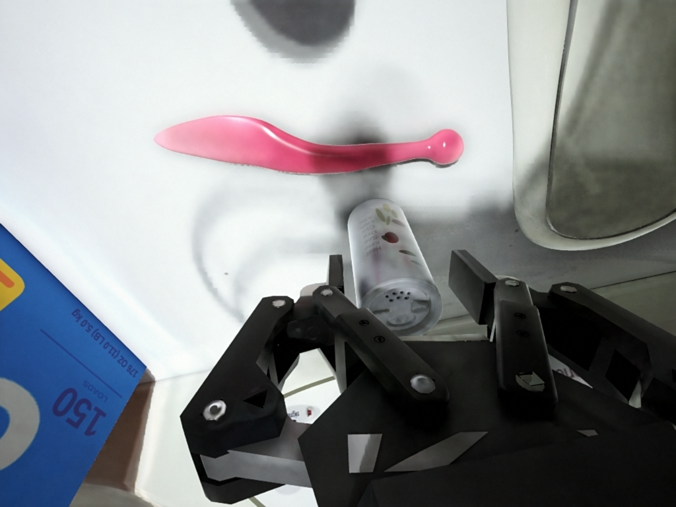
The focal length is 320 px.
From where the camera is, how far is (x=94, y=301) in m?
0.261

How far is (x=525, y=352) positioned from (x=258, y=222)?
18.2 cm

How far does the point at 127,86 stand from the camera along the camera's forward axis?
175 millimetres

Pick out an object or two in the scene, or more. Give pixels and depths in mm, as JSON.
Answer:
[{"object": "pink utensil", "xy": [183, 138], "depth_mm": 187}, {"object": "white shaker can", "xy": [413, 306], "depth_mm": 154}]

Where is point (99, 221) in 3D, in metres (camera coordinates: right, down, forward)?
(-0.166, -0.022, 0.221)

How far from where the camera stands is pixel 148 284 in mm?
252

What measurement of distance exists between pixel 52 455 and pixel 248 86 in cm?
27.2

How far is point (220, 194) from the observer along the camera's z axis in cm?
21.1

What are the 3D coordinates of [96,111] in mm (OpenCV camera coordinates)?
(-138, -82, 182)

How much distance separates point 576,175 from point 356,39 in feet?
0.508

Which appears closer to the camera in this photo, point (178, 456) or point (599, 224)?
point (599, 224)

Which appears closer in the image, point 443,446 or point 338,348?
point 443,446

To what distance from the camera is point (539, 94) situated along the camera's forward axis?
174 millimetres

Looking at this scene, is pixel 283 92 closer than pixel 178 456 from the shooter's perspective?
Yes

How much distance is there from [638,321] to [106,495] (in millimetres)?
434

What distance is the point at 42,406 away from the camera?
8.47 inches

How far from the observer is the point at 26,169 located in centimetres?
20.0

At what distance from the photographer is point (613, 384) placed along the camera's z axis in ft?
0.330
